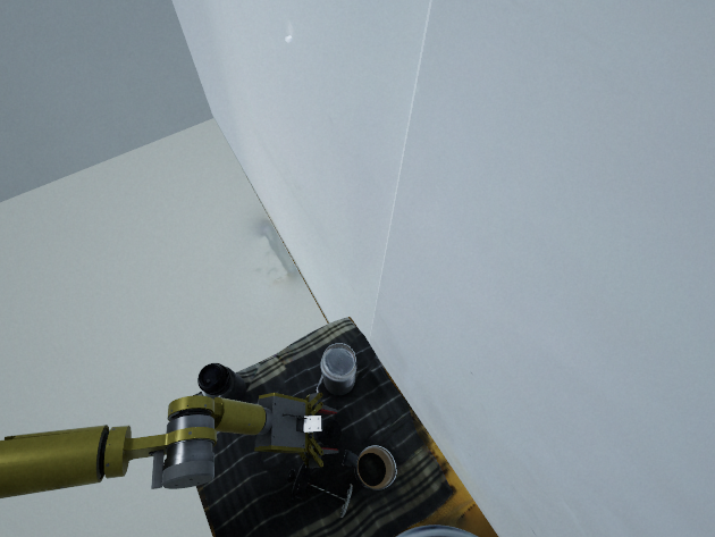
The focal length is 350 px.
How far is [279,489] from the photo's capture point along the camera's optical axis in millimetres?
727

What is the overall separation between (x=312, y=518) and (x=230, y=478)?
0.193 m

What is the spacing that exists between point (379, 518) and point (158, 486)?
0.485 m

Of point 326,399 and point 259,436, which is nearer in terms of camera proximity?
point 259,436

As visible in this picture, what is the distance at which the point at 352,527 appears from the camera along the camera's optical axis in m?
0.700

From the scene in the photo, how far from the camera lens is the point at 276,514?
0.702 meters

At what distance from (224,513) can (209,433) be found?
1.275ft

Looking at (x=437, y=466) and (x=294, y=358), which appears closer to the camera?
(x=437, y=466)

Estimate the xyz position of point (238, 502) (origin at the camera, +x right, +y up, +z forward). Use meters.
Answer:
(-0.254, -0.511, 0.710)

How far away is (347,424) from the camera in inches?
31.77

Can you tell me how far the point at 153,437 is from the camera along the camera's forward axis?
434 millimetres

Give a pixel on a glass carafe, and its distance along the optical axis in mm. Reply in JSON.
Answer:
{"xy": [376, 462], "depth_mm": 759}

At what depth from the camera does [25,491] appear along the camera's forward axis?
367 mm

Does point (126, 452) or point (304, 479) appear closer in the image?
point (126, 452)

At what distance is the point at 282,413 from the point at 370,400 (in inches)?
11.33

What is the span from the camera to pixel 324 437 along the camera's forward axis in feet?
2.449

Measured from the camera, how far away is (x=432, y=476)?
75.8 cm

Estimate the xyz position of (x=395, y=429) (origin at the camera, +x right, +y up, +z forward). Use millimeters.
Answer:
(81, -389, 801)

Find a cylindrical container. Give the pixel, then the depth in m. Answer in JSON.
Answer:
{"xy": [334, 366], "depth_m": 0.741}
